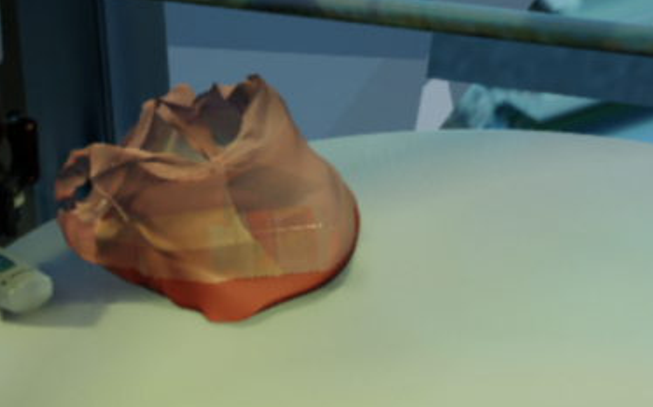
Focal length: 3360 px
distance from camera to the red plastic bag located at 171,205 in metres? Number only.
Answer: 2.71
Give the depth of the small white bottle located at 9,285 relative to the camera. (Unit: metres) Number only.
Answer: 2.75
Let me know the depth of point 508,20. (Unit: metres) Number only.
Answer: 3.58
How distant is the small white bottle located at 9,285 from the red plastic bag located at 171,205 in metres? Number only.
Answer: 0.15
How far would I have to move to get from point 110,285 to point 372,374 in a straight line in metres? Number only.
Answer: 0.27
